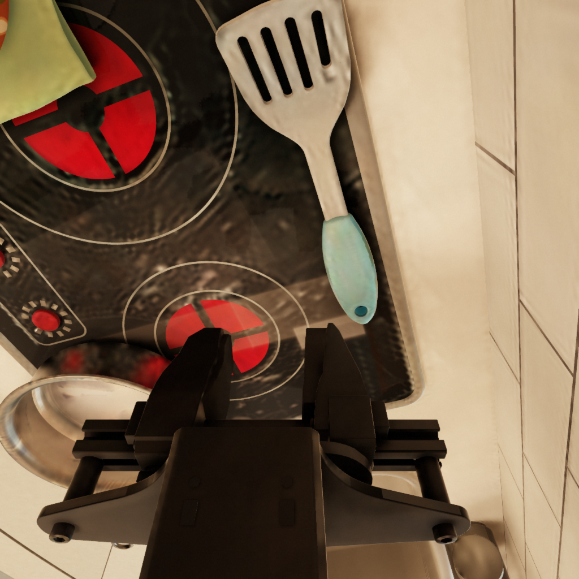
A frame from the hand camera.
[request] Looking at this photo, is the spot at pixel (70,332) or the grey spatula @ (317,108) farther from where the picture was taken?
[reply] the spot at pixel (70,332)
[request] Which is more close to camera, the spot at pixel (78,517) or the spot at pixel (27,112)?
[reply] the spot at pixel (78,517)
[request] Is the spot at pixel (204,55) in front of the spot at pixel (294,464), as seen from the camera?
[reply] no
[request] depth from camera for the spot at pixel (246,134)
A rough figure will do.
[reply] 0.15 metres
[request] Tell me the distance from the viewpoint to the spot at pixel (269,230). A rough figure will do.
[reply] 0.18 metres
